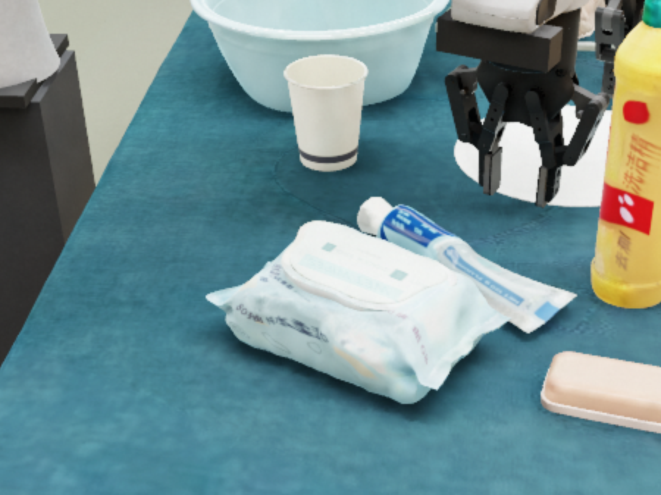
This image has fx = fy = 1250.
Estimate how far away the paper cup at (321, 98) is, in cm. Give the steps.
Physical size ≈ 10.5 cm
Edges: (312, 168), (328, 54)
Size in pixels = √((328 − 312)² + (168 − 54)²) = 115 px
Depth = focal length × physical size / size in pixels = 1250 × 10.5 / 115 = 114.1 cm
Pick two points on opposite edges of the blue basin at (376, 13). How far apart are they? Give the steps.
Physical size ≈ 21.3 cm
Edges: (214, 36), (433, 18)
Size in pixels = √((433 − 214)² + (36 − 18)²) = 220 px
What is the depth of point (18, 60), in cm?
128.2
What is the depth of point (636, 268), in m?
0.92
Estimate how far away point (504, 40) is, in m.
0.91
